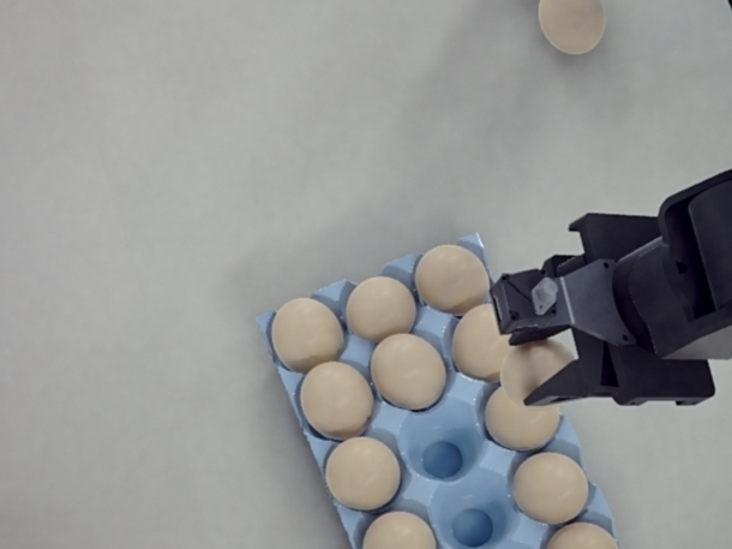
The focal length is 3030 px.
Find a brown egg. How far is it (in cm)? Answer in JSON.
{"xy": [395, 304], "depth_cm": 176.6}
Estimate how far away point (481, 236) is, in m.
1.842
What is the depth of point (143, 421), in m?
1.796
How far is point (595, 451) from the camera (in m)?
1.783
